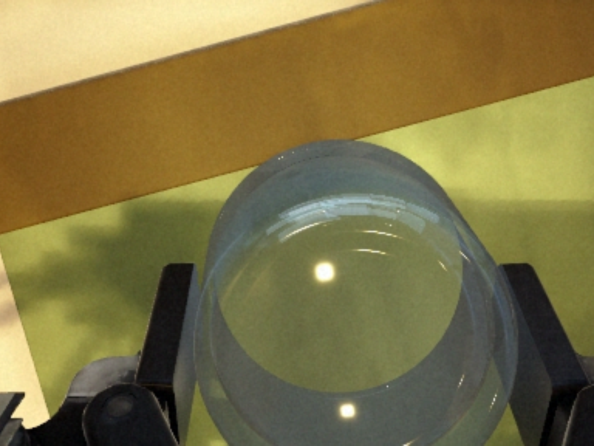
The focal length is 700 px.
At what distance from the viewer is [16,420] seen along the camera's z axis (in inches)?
4.12

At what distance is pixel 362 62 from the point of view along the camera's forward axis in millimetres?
202

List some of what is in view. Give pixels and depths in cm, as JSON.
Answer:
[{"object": "drinking glass", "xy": [373, 343], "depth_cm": 12.7}]

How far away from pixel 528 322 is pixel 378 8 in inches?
4.25

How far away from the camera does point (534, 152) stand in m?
0.204

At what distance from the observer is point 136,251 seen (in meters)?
0.208

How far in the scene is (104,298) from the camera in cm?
21.0

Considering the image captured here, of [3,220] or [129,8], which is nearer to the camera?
[3,220]

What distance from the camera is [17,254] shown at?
209mm

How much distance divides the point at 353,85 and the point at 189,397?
10.6 cm

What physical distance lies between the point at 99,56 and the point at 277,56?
0.074 meters

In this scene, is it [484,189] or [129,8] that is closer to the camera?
[484,189]

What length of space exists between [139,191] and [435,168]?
8.8 cm

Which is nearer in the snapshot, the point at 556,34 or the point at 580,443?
the point at 580,443

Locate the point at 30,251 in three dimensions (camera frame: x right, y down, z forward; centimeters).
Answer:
(-8.0, 0.9, 20.8)

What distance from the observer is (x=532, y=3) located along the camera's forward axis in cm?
19.9

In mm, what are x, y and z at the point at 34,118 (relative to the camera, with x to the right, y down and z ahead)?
(-77, -31, 204)

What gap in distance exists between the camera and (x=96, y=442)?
0.104 meters
